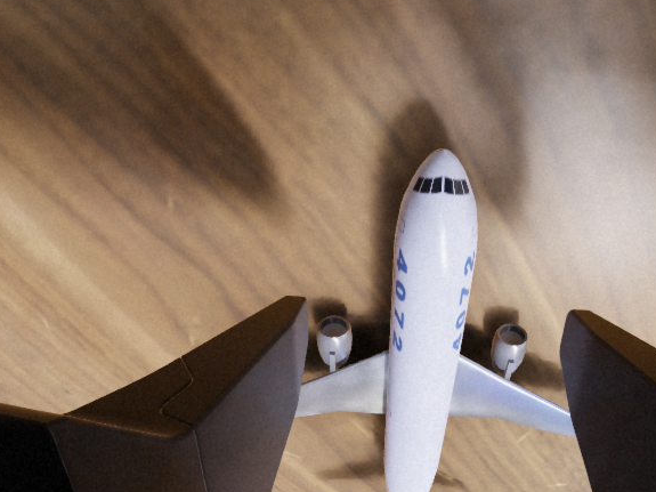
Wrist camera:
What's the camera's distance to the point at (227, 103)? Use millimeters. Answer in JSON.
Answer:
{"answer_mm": 115}
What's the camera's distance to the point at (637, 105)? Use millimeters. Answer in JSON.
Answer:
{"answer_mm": 102}
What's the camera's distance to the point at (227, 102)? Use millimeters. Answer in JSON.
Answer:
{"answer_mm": 115}
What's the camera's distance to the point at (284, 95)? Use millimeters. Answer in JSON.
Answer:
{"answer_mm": 112}
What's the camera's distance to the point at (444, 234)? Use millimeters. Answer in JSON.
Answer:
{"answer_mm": 101}
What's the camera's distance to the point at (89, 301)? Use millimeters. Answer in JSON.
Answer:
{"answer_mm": 158}
